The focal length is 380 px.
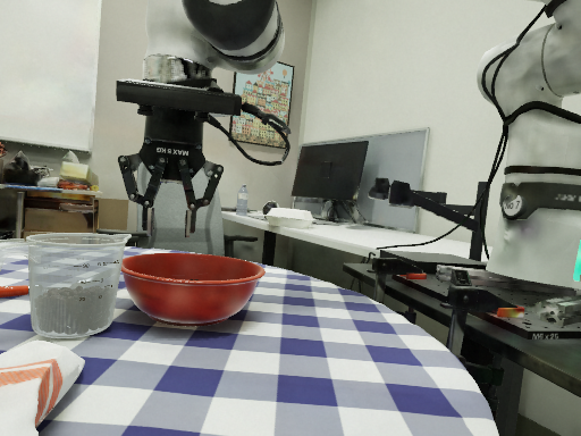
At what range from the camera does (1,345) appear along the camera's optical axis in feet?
1.013

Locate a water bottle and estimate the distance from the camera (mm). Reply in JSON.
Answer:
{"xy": [241, 196], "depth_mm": 2104}

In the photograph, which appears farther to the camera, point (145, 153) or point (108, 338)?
point (145, 153)

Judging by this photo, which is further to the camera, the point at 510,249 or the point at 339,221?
the point at 339,221

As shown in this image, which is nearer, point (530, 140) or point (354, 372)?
point (354, 372)

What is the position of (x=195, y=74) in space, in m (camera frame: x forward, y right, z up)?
(0.472, -0.118, 0.179)

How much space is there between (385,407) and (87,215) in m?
2.042

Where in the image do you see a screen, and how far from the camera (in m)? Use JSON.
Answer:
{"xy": [327, 174], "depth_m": 2.337}

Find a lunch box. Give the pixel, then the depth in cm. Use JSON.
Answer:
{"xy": [296, 216], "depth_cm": 159.8}

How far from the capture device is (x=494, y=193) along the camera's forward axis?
1643 mm

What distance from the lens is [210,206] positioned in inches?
80.85

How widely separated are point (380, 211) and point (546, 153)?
165.0 cm

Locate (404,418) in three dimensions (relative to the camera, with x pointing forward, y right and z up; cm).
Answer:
(25.8, 7.8, -13.7)

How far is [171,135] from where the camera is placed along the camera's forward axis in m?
0.470

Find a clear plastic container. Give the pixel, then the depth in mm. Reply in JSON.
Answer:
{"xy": [81, 292], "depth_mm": 328}

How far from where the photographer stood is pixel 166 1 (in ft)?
1.501

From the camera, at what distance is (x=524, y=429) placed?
58.45 inches

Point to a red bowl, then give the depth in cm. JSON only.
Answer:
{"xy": [150, 283], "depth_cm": 35.9}

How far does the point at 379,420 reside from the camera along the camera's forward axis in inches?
9.95

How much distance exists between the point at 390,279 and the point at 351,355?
374 mm

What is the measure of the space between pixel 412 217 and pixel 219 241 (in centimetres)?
103.1

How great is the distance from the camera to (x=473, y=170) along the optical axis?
5.672ft
